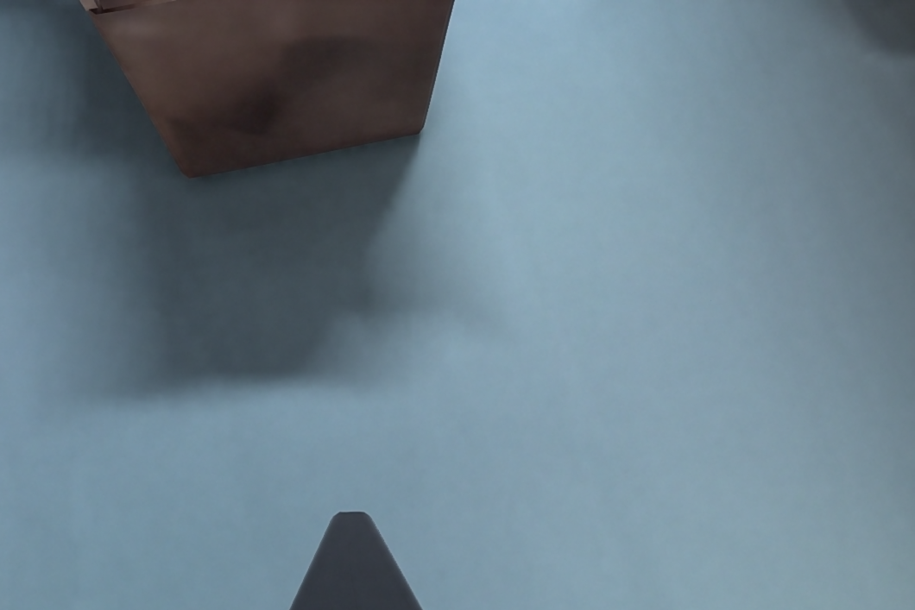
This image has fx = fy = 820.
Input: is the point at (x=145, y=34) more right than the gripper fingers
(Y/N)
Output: N
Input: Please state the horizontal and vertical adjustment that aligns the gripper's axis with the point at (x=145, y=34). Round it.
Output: 0.06 m left; 0.04 m up
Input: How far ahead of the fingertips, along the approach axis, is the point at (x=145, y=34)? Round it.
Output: 0.18 m
